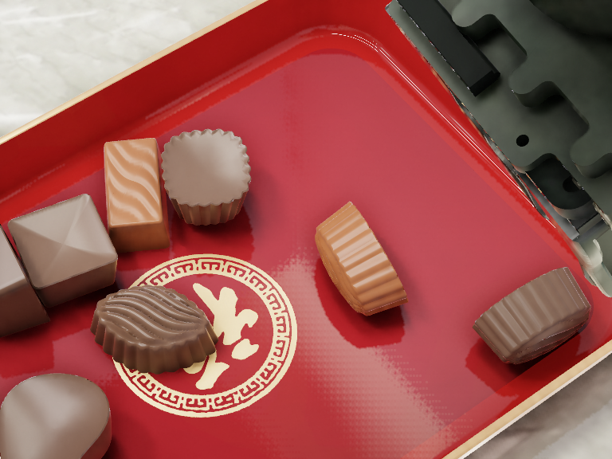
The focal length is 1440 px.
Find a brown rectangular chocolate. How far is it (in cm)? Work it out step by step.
Position in the image: (135, 207)
Edges: (130, 139), (140, 250)
Size in pixels = sqrt((140 - 130)^2 + (250 - 139)^2) = 111 px
True size: about 3.6 cm
Distance from the camera = focal length * true size / size in pixels = 1440 * 3.6 / 111 = 46.7 cm
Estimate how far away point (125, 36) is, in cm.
50.0
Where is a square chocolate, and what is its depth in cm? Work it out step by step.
Position in the image: (77, 258)
Edges: (49, 206), (84, 294)
Size in pixels = sqrt((84 - 49)^2 + (294 - 206)^2) = 95 px
True size: about 2.9 cm
Distance from the camera = focal length * true size / size in pixels = 1440 * 2.9 / 95 = 44.0 cm
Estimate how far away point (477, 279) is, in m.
0.441
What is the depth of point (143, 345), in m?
0.415
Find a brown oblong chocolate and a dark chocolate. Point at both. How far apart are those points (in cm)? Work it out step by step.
Brown oblong chocolate: pixel (341, 242), depth: about 42.4 cm
Dark chocolate: pixel (554, 302), depth: about 41.4 cm
Gap in the image plane: about 6.3 cm
Depth gap = 42.4 - 41.4 = 1.0 cm
Distance = sqrt(gap in the image plane^2 + depth gap^2) = sqrt(6.3^2 + 1.0^2) = 6.4 cm
